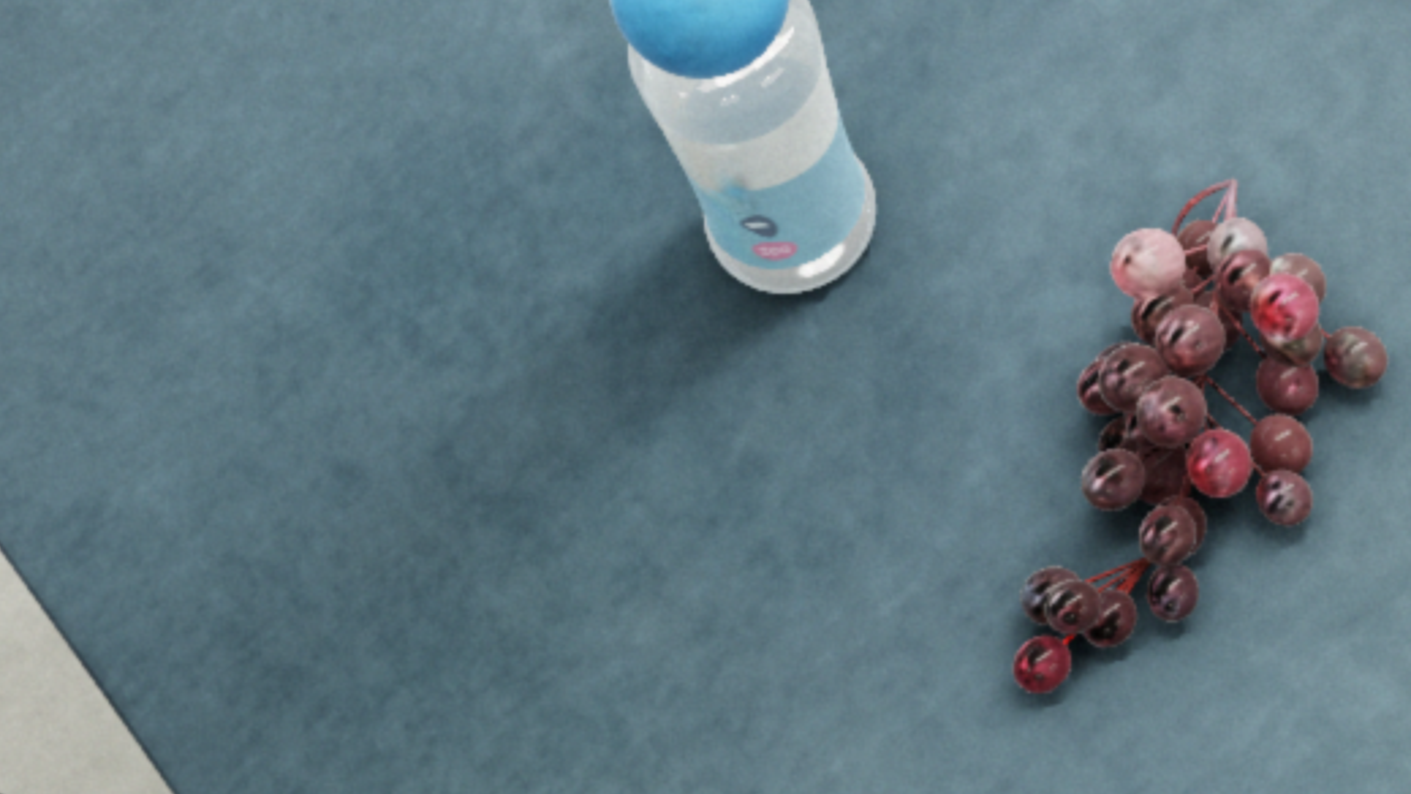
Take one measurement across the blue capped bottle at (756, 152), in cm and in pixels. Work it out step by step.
Real size ≈ 5.1 cm
Edge pixels: (688, 179), (842, 120)
Size in pixels = sqrt((842 - 688)^2 + (179 - 120)^2) = 165 px
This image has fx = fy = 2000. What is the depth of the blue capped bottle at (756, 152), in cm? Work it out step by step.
Distance = focal length * real size / size in pixels = 2000 * 5.1 / 165 = 61.8 cm
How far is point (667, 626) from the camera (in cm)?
62.8
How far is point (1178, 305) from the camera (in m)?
0.604
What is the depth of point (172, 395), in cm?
68.7
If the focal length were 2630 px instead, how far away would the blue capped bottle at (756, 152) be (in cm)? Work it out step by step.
Distance = focal length * real size / size in pixels = 2630 * 5.1 / 165 = 81.3 cm
